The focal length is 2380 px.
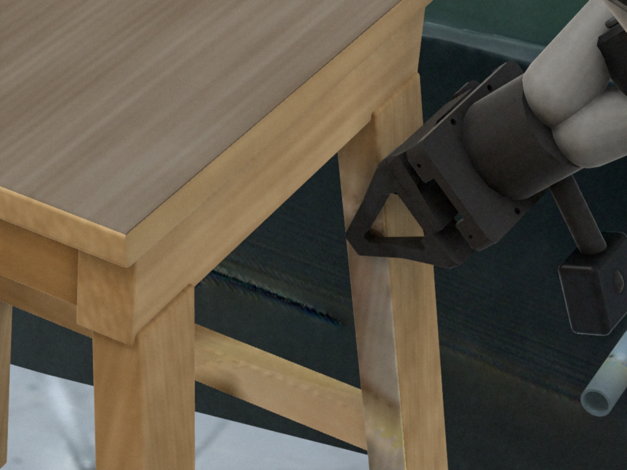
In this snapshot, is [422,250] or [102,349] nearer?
[102,349]

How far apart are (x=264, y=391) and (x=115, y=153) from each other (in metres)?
0.413

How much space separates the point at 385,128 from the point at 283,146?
117 mm

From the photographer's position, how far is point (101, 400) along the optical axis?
1085mm

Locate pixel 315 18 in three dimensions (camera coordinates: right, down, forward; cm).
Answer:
(0.1, -10.8, 118.2)

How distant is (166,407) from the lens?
1097 millimetres

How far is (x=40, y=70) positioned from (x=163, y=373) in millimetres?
156

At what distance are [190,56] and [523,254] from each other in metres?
0.520

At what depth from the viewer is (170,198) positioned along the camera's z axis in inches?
40.93

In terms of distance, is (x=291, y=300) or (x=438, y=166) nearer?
(x=438, y=166)

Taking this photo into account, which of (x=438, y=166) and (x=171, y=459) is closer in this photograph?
(x=171, y=459)

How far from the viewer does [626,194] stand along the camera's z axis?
1.564 metres

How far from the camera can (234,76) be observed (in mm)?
1128

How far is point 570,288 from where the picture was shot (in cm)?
123.3

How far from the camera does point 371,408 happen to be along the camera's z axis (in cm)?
136.4

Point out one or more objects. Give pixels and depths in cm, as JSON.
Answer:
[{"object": "grey pipe stub", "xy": [595, 396], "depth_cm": 154.5}]

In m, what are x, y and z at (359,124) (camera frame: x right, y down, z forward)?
(0.024, -0.057, 1.223)

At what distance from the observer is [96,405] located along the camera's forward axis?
1088mm
